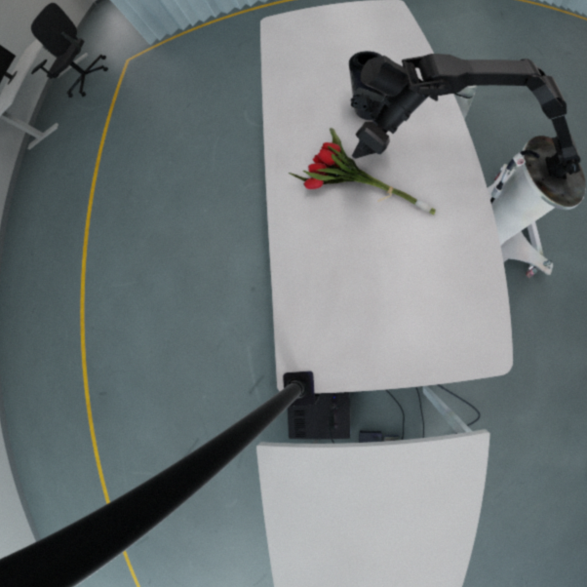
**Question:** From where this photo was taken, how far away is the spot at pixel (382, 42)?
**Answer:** ~2.5 ft

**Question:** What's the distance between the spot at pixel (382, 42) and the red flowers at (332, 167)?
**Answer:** ~1.9 ft

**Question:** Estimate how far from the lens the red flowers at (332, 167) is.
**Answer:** ~2.4 ft

